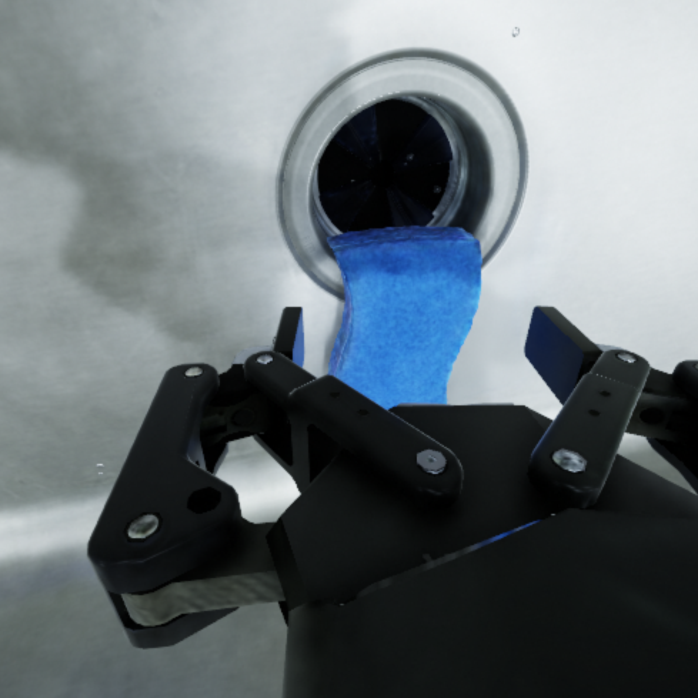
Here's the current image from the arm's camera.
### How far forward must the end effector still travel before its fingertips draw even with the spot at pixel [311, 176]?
4.6 cm.

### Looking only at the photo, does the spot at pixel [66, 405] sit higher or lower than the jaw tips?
Lower.

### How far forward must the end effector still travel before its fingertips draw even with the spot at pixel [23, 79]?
1.9 cm.

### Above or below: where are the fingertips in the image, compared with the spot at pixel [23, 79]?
Below.

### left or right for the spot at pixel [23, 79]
Left.

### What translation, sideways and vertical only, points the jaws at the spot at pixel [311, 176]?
Left: 4.2 cm, then up: 4.9 cm.

